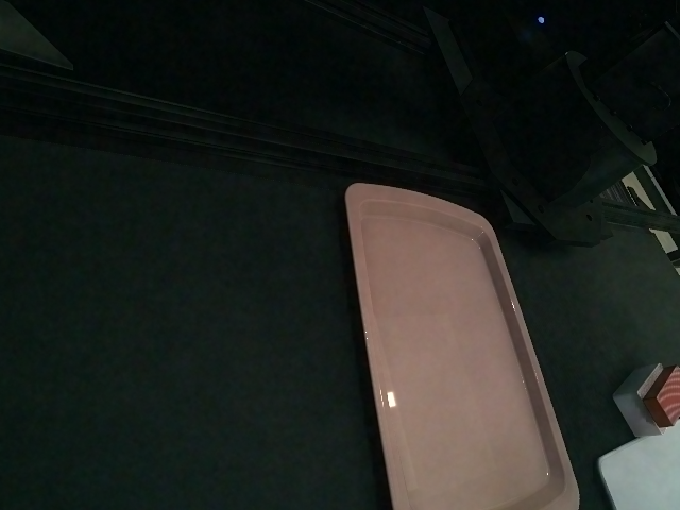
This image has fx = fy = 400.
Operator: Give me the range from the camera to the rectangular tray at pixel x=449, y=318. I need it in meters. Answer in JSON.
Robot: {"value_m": 0.272}
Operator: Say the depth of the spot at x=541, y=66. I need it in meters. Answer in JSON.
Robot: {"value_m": 0.400}
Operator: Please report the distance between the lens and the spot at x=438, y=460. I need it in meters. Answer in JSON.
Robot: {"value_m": 0.218}
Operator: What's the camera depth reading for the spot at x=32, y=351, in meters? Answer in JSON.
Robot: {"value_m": 0.150}
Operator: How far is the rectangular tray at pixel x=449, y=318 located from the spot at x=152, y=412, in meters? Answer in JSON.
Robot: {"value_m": 0.188}
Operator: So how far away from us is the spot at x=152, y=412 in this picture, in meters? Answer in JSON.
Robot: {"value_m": 0.162}
